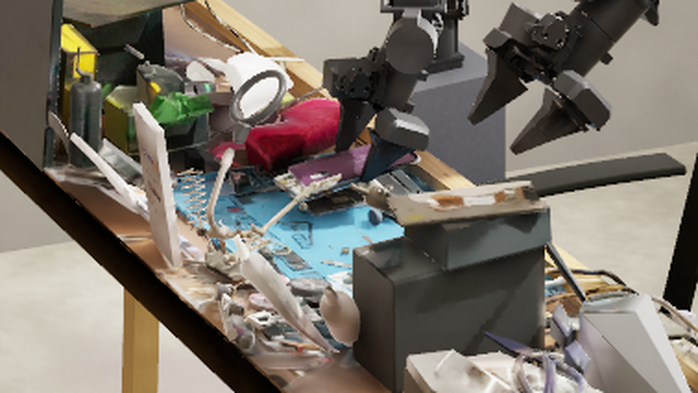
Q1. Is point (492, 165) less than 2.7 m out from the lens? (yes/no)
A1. No.

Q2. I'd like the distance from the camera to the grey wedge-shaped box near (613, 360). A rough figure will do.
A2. The photo places the grey wedge-shaped box near (613, 360) at a depth of 3.3 m.

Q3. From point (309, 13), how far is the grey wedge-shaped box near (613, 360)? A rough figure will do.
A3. distance from point (309, 13) to the grey wedge-shaped box near (613, 360) is roughly 2.4 m

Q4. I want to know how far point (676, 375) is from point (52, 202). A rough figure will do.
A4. From point (676, 375) to point (52, 202) it is 0.9 m.

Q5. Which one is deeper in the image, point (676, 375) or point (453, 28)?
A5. Comparing point (676, 375) and point (453, 28), the more distant object is point (453, 28).

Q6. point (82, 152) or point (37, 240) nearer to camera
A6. Between point (82, 152) and point (37, 240), the one closer to the camera is point (82, 152).

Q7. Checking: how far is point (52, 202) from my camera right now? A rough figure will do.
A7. The depth of point (52, 202) is 3.9 m.

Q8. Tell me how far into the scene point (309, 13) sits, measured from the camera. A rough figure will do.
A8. Point (309, 13) is at a depth of 5.6 m.

